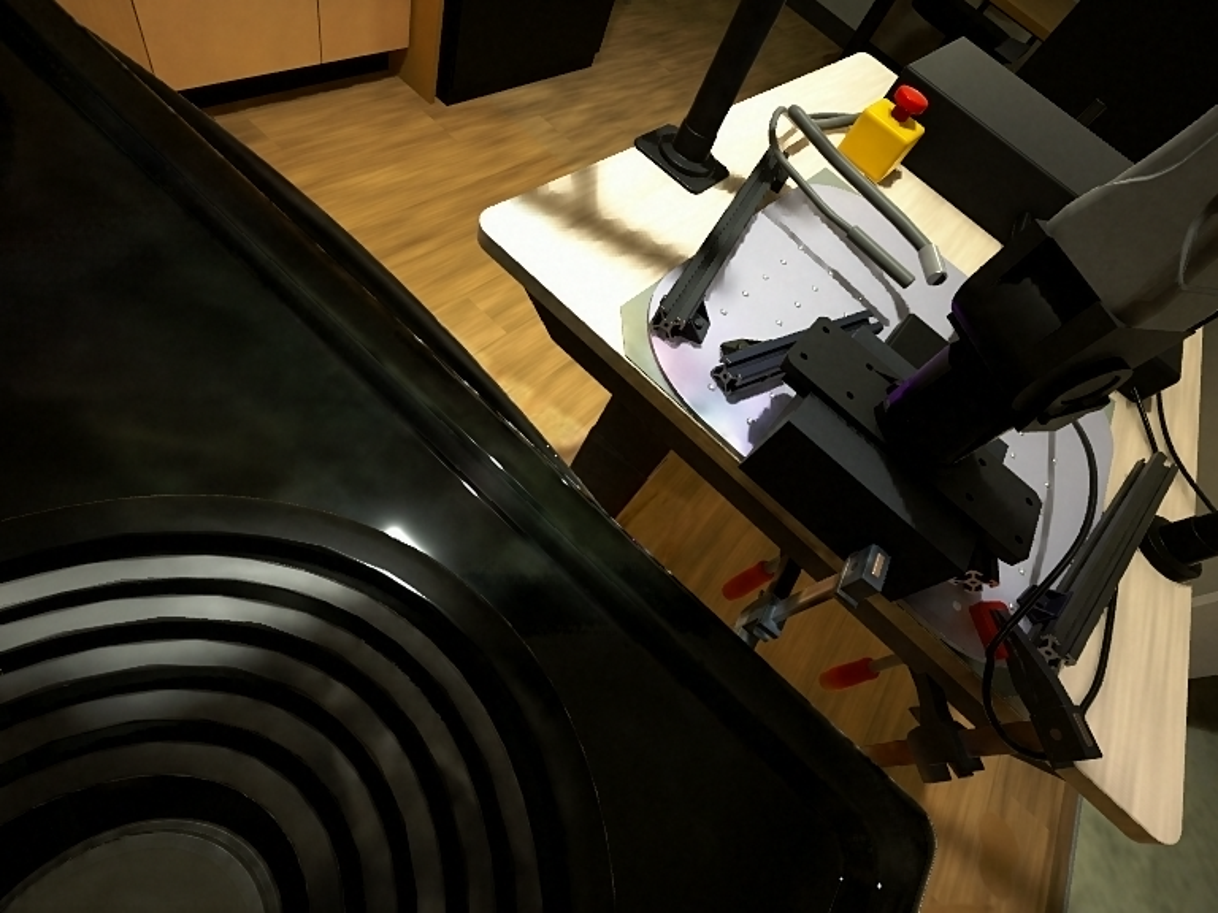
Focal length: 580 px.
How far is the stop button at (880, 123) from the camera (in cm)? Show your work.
True span ~ 7.2 cm
Edge pixels: (864, 110), (910, 148)
Span in pixels = sqrt((910 - 864)**2 + (148 - 110)**2) = 60 px
Depth = focal length * true span / span in pixels = 580 * 7.2 / 60 = 69.6 cm
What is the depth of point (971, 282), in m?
0.304
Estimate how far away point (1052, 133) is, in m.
0.791
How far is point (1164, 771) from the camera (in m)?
0.420
